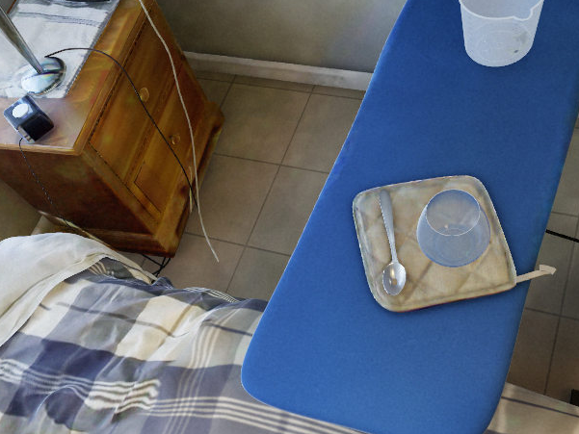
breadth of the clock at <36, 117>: 10.6 centimeters.
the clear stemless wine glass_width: 10.2 centimeters.
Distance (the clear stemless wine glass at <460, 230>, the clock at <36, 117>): 111.0 centimeters.
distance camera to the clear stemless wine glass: 89.6 centimeters.
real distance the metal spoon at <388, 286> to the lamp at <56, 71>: 120.0 centimeters.
